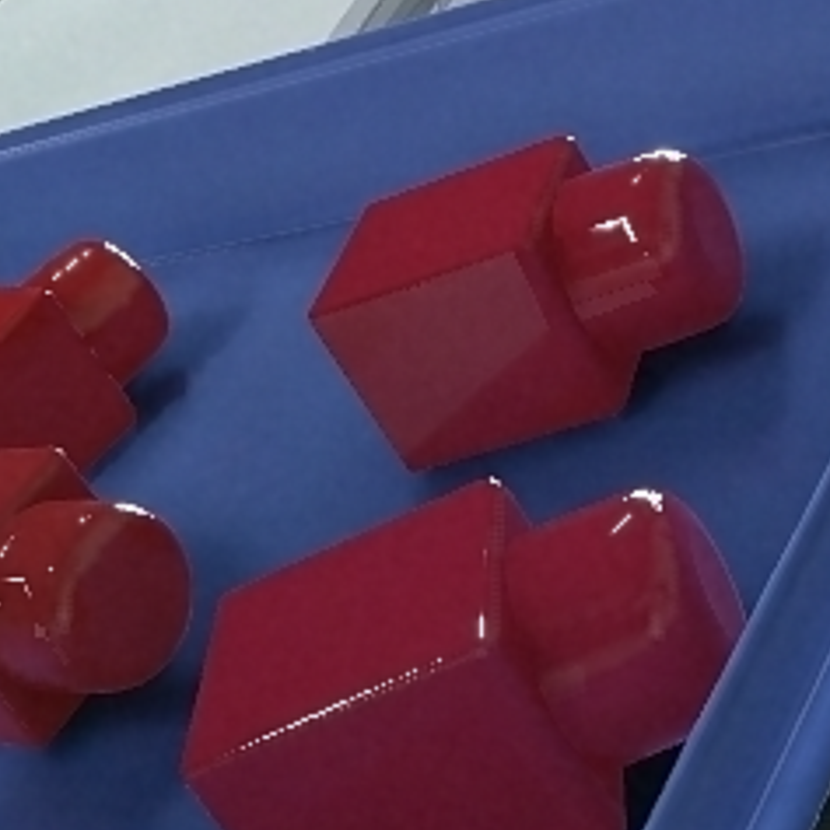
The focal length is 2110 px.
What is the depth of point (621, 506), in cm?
22.8
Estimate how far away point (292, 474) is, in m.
0.342
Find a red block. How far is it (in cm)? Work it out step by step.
Pixel: (362, 803)
Edge pixels: (211, 815), (731, 583)
Span in pixels = sqrt((731 - 211)**2 + (815 - 583)**2) = 569 px
Real span ~ 6.1 cm
Depth = focal length * real span / span in pixels = 2110 * 6.1 / 569 = 22.6 cm
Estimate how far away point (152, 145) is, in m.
0.450
